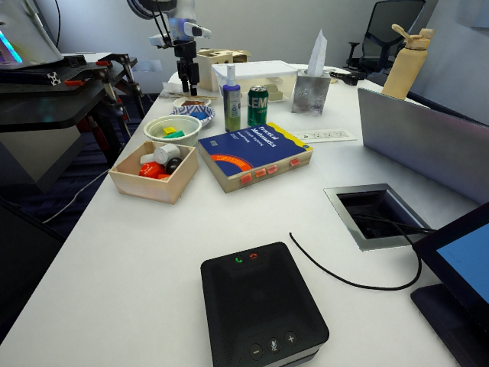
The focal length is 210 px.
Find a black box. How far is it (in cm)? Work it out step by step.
Pixel: (266, 290)
Endpoints: (206, 315), (314, 300)
Span in the image = √((314 - 206)² + (315 - 300)²) = 109 px
Real span ≈ 11.8 cm
Distance = focal length × real span / span in the image = 210 × 11.8 / 109 = 22.7 cm
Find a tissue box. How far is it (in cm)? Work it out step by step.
Pixel: (312, 78)
Endpoints: (298, 68), (329, 74)
Span in the image = √((329 - 298)² + (74 - 68)²) = 32 px
Real span ≈ 11.7 cm
Distance = focal length × real span / span in the image = 210 × 11.7 / 32 = 76.8 cm
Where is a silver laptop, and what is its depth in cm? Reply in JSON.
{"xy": [465, 146], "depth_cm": 35.3}
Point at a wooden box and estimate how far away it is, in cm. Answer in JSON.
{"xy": [123, 180], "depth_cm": 41.4}
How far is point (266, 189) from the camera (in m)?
0.465
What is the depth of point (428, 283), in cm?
31.3
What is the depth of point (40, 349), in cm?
24.8
